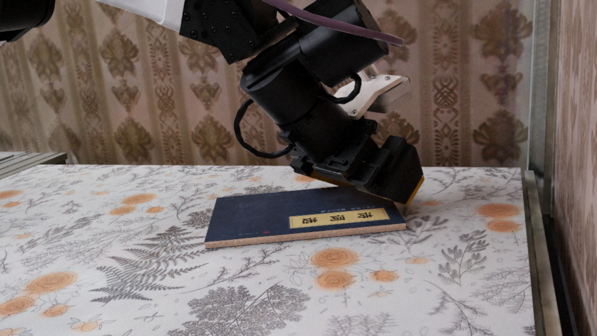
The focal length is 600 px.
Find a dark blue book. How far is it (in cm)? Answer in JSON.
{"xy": [287, 215], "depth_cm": 59.3}
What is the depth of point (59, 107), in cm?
100.5
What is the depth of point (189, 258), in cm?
53.0
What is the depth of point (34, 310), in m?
0.46
